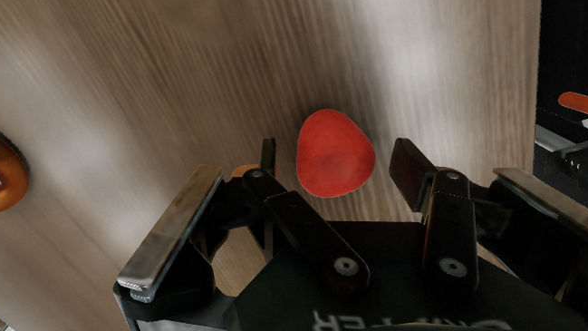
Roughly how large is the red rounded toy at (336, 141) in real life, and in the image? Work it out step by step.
Real size ≈ 4.3 cm
Opposite edges: (336, 110), (336, 196)
Size in pixels = 196 - 110 = 86 px
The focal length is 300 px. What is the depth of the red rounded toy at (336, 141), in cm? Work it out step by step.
Depth = focal length × real size / size in pixels = 300 × 4.3 / 86 = 15.0 cm
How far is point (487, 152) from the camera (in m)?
0.182
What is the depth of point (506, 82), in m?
0.161
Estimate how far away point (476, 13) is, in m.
0.146
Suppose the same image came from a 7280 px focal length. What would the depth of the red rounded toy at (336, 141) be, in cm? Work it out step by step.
Depth = focal length × real size / size in pixels = 7280 × 4.3 / 86 = 364.0 cm
